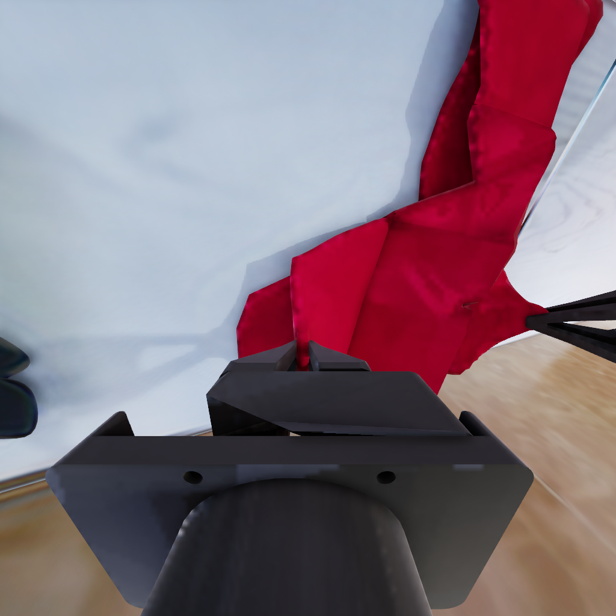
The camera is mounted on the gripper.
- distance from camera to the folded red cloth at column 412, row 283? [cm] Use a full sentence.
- The depth of the folded red cloth at column 412, row 283 is 16.4 centimeters.
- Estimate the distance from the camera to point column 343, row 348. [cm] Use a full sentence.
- From the lens, point column 343, row 348 is about 18.8 centimeters away.
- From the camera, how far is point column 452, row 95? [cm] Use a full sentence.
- From the look of it, point column 452, row 95 is 13.4 centimeters from the camera.
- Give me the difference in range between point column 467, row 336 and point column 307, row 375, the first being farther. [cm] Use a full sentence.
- The depth gap between point column 307, row 375 and the farther point column 467, row 336 is 17.7 centimeters.
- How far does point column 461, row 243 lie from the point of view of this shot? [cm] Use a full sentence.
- In camera coordinates, point column 461, row 243 has a depth of 14.7 centimeters.
